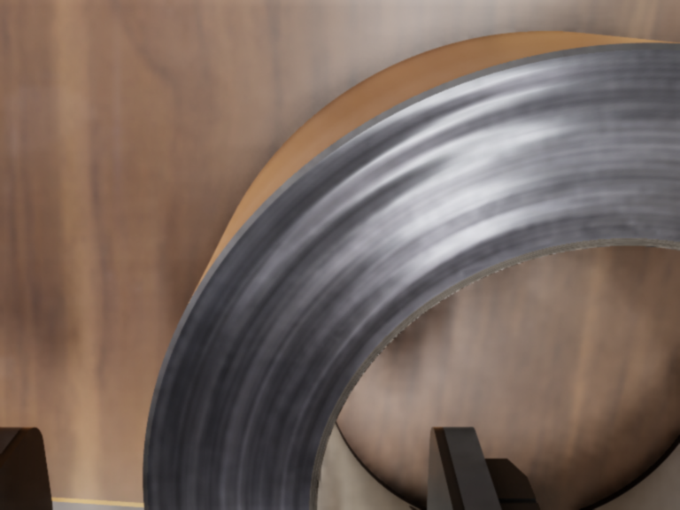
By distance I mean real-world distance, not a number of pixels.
line length point [68, 444] to point [445, 374] = 8.6 centimeters.
point [68, 444] camera distance = 16.9 centimeters.
how much farther point [445, 374] is than point [398, 283] = 6.2 centimeters.
d(point [524, 151], point [278, 333]) = 4.1 centimeters.
point [119, 417] depth estimate = 16.7 centimeters.
distance from camera to point [308, 434] = 10.9 centimeters.
point [524, 151] camera depth = 9.6 centimeters.
